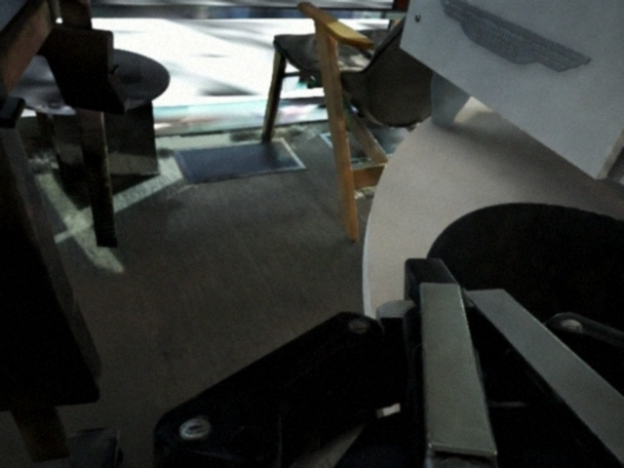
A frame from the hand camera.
The wooden chair at (342, 56) is at a depth of 164.5 centimeters.
The camera sees point (560, 323) at a depth of 12.0 centimeters.
Of point (136, 118) and point (391, 455), the lower depth value goes to point (391, 455).
Point (75, 90) appears at a camera distance of 32.6 centimeters.
The estimated depth of point (355, 46) from the camera is 128.4 centimeters.
